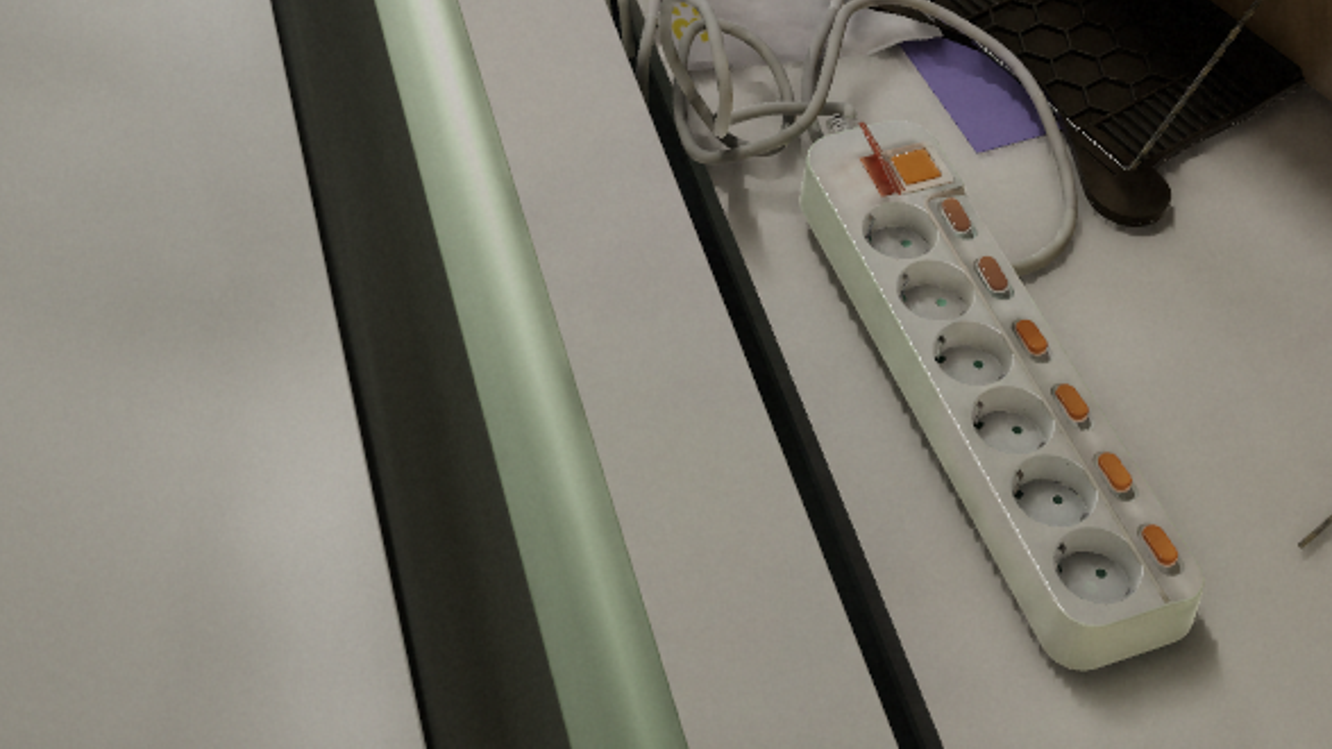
the white power strip real width = 7.9 centimetres
nearer to lens (the white power strip / the light grey cable at (738, 148)) = the white power strip
